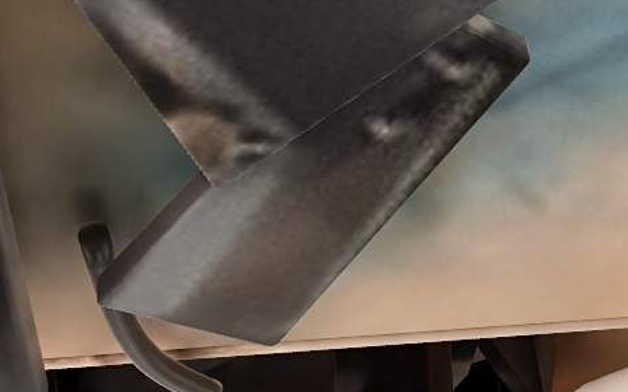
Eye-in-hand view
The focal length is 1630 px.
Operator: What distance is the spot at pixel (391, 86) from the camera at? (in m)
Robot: Close to 0.189 m.
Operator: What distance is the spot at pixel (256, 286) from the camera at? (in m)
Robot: Close to 0.198 m.
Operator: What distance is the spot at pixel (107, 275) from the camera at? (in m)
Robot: Close to 0.194 m.
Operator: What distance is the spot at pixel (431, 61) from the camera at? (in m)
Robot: Close to 0.188 m.
